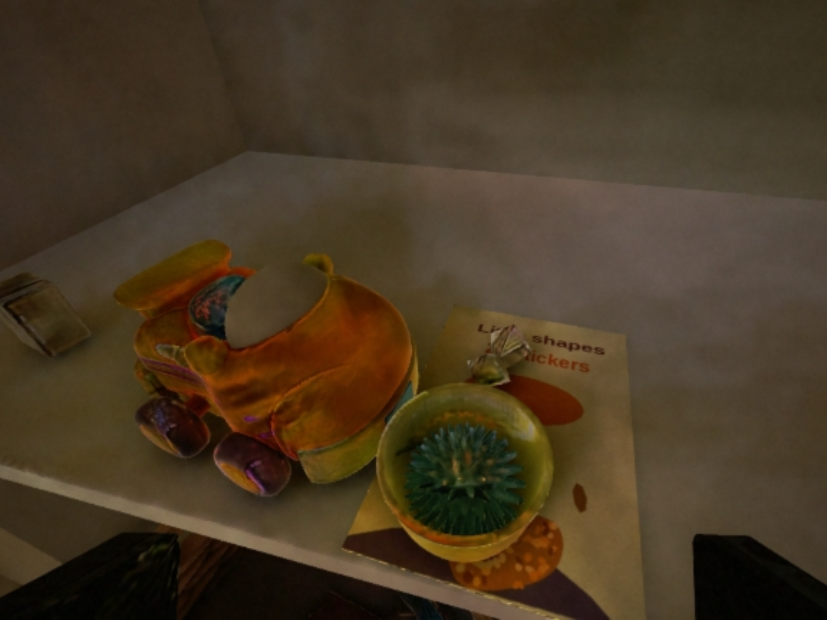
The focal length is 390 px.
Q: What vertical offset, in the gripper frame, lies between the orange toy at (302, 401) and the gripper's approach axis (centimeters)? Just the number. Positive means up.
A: 1.7
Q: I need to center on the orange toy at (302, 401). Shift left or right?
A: left
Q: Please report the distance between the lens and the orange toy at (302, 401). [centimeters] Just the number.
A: 13.5
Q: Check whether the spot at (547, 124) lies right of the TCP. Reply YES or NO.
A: YES
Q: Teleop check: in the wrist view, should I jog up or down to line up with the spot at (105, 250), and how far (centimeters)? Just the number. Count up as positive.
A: 10.9
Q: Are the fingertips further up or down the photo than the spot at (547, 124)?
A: down
